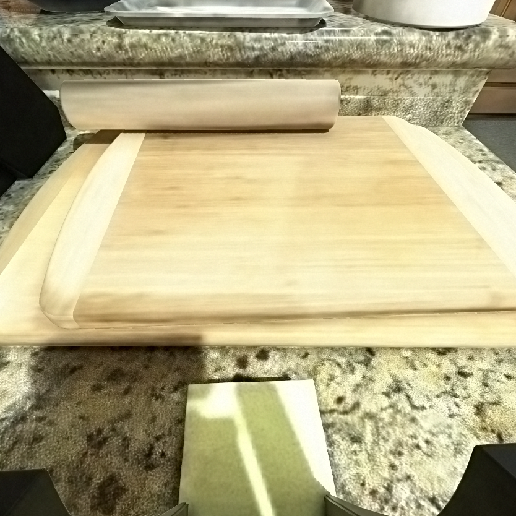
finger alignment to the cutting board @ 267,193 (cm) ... 2.0 right, 14.5 up
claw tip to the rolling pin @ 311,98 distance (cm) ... 33.3
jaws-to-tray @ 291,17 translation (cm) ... 5.0 right, 32.6 up, 23.9 forward
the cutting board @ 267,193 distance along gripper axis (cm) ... 15.3
